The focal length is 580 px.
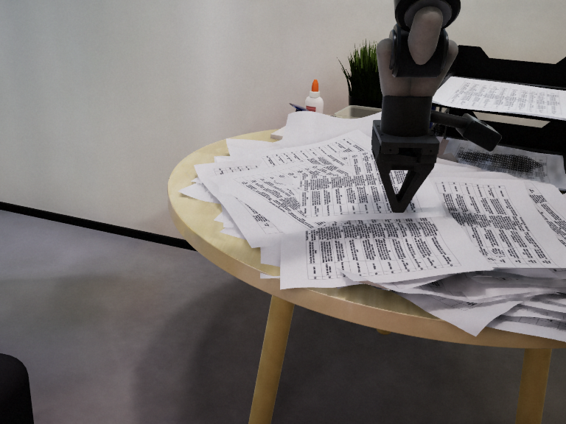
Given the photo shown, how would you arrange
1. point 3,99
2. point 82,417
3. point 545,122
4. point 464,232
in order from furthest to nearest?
point 3,99 > point 545,122 > point 82,417 > point 464,232

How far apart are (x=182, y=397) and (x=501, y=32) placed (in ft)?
3.232

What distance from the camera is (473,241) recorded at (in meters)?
0.682

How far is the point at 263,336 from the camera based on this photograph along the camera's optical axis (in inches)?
50.40

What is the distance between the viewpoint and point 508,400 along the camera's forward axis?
113.3 cm

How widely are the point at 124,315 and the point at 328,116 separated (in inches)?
26.13

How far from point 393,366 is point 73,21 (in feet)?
3.885

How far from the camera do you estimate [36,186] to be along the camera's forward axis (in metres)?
1.758

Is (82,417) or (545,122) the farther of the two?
(545,122)

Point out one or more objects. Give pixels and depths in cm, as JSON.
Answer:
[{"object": "white printed sheet", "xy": [410, 246], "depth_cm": 66.2}]

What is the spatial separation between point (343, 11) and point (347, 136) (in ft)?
1.442

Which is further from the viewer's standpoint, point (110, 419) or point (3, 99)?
point (3, 99)

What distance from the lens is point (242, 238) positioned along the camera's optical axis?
2.300 feet

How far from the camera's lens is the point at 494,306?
567mm

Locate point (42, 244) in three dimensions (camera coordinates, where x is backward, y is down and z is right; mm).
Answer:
(-1623, 90, -678)

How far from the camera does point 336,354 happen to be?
1235mm

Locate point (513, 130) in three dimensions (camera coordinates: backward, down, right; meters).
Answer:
(-1.156, -0.163, 0.462)

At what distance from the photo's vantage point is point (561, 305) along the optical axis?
578 mm
